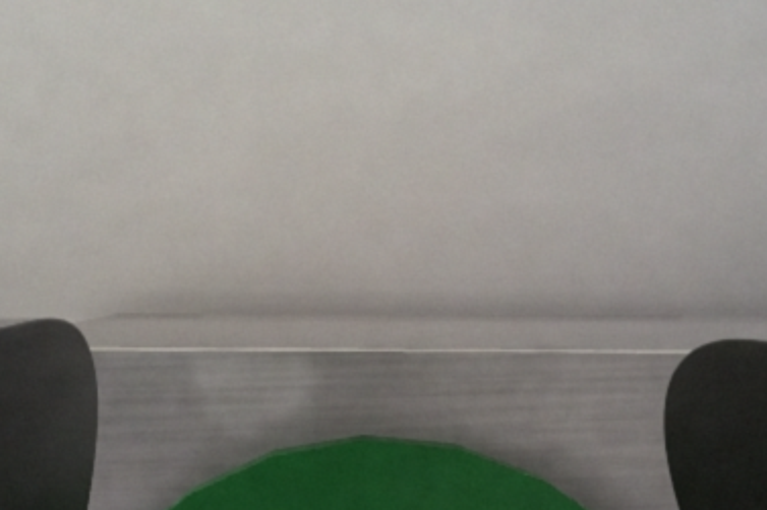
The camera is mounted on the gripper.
<question>Which way should I jog the tool to line it up with point (287, 15), left or right?</question>
<answer>left</answer>
